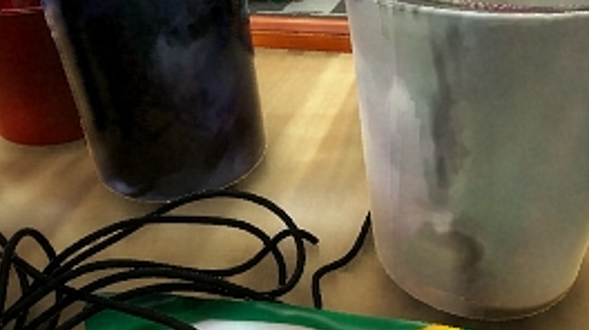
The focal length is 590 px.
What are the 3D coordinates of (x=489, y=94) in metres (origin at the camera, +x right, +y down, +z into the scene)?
(0.053, -0.019, 0.154)

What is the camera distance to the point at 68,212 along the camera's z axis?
0.297m

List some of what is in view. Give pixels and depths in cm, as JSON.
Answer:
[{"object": "dark bottle", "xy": [190, 99], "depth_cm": 26.3}, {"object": "white cup", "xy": [451, 94], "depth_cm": 16.0}]

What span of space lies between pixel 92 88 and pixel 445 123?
6.47 inches

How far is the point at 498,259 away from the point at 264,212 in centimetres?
12.2

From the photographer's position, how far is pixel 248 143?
29.6 centimetres

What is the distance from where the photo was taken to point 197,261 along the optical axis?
258mm

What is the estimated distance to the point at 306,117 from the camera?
0.357 metres

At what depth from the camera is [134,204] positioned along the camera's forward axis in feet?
0.978

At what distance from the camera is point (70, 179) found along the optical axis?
323 mm

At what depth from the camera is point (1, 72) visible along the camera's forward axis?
1.077ft

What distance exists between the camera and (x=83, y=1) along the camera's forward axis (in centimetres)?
23.7

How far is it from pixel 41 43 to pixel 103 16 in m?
0.100

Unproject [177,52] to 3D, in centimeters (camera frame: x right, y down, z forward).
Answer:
(-4.9, -4.8, 25.1)
